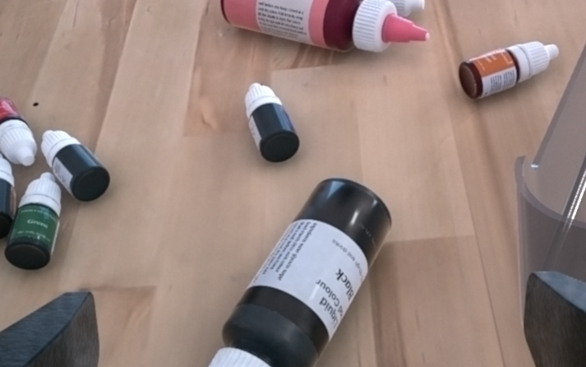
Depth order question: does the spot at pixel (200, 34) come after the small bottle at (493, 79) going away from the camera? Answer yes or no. yes
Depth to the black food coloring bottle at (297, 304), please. 10.4 inches
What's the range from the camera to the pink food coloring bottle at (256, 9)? 16.5 inches
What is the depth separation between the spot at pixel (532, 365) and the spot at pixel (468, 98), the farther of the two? 4.2 inches
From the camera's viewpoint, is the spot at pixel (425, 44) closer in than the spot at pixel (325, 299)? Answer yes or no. no
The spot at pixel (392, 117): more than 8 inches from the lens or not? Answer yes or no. yes
